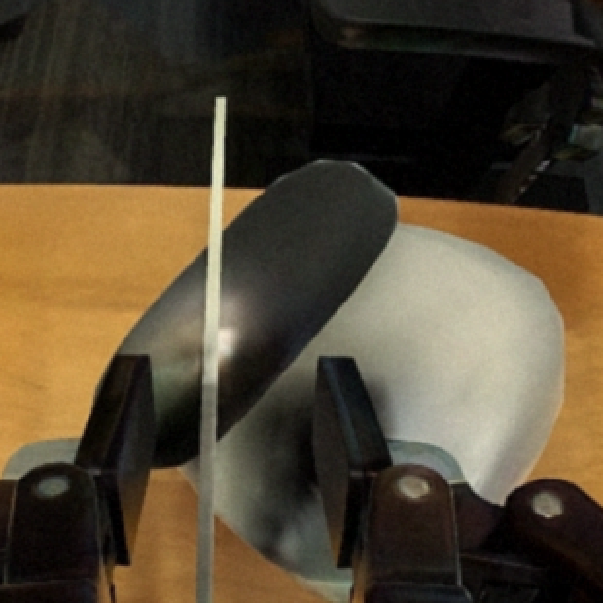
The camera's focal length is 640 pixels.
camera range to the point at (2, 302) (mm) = 287
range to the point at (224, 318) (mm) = 145
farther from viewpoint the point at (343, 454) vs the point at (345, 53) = point at (345, 53)
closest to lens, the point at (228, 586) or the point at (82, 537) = point at (82, 537)
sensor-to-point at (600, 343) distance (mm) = 312
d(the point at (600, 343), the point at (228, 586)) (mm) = 220
